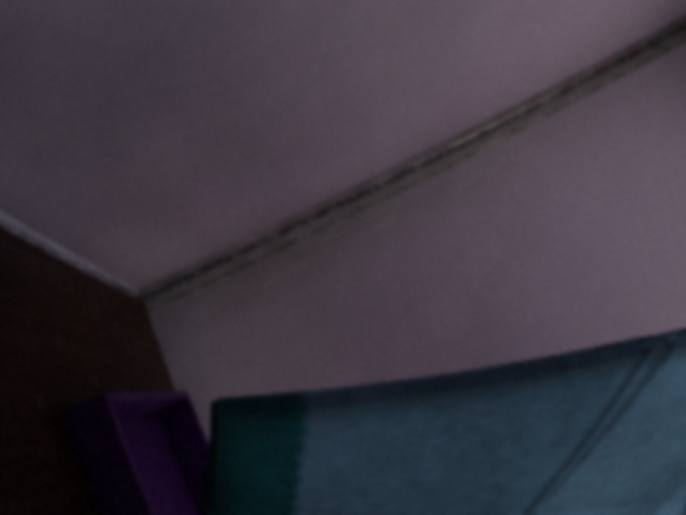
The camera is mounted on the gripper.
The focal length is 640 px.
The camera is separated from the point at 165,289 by 863 mm.
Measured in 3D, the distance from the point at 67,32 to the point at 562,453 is 411 mm.
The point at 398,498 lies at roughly 109 mm from the camera.
